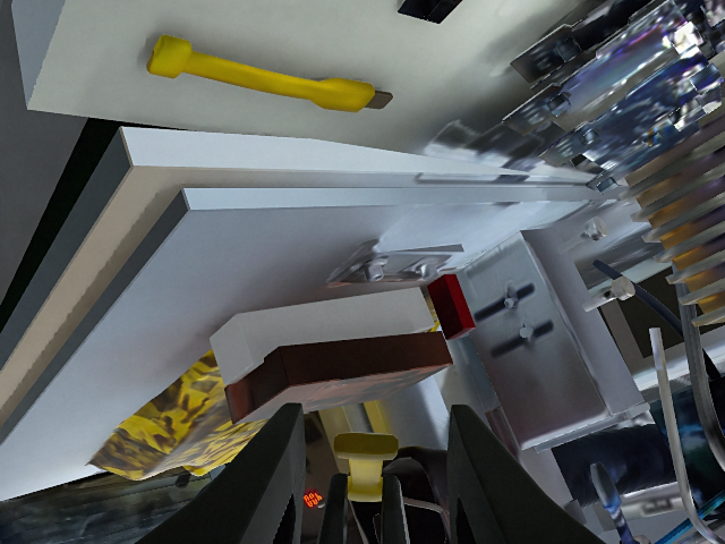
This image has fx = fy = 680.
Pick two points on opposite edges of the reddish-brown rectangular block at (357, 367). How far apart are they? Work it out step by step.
Actual size ≈ 9.8 cm
Opposite edges: (224, 391), (449, 352)
Size in the image = √((449 - 224)² + (391 - 352)²) = 228 px
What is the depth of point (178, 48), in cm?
14.7
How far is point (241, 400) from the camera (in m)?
0.273
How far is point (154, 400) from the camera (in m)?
0.347
